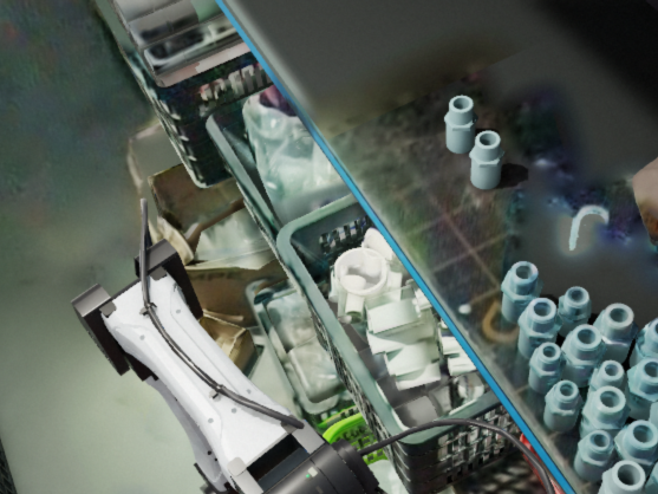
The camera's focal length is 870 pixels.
Tell me the width of the pipe fitting at pixel (464,116) in the real world. No need to be exact.
That'd be about 3 cm.
Between the pipe fitting at pixel (464,116) and the slatted crate at pixel (310,254), which is at greater depth?
The slatted crate, by depth.
How long does the pipe fitting at pixel (464,116) measure from end to end? No need to be exact.
6 cm, roughly.
